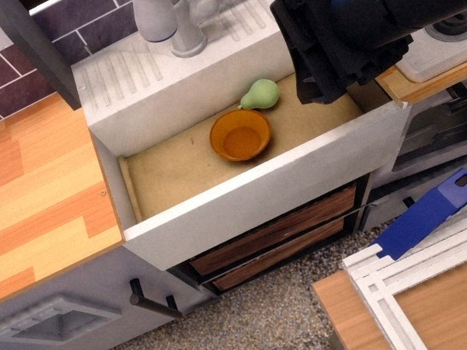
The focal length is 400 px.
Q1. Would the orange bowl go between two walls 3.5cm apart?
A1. No

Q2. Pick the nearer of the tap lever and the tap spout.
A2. tap spout

